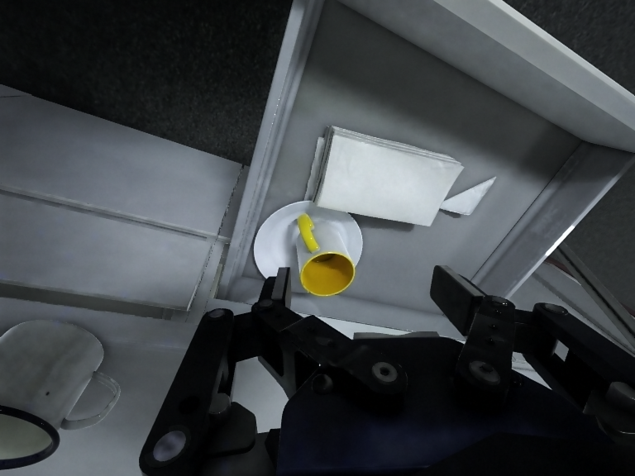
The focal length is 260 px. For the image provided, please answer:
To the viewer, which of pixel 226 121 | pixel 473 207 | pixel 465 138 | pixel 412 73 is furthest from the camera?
pixel 226 121

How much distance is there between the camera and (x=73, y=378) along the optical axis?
22.6cm

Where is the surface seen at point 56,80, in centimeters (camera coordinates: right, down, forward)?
(-84.5, -51.0, 84.7)

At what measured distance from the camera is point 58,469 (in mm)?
370

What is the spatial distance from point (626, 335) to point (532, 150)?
0.754m

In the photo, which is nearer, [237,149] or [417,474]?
[417,474]

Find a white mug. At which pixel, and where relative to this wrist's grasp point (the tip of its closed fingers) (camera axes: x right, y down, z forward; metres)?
(331, 275), offset (-0.003, 0.041, 0.271)

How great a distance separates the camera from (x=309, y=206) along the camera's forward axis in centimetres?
41.9

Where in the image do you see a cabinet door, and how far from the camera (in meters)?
[69, 165], 0.515 meters

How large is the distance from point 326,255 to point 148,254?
28.0 centimetres

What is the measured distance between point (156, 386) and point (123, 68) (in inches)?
39.96

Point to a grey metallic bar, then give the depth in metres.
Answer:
(608, 304), 0.821 metres

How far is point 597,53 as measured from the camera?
3.420 ft

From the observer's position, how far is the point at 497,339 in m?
0.082

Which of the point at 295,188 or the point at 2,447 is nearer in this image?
the point at 2,447

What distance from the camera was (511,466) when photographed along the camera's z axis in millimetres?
33

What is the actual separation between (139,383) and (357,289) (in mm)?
381

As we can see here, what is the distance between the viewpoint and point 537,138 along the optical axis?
429 mm

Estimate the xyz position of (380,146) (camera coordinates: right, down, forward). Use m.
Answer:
(0.087, -0.126, 0.361)

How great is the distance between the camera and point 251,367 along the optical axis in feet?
1.044
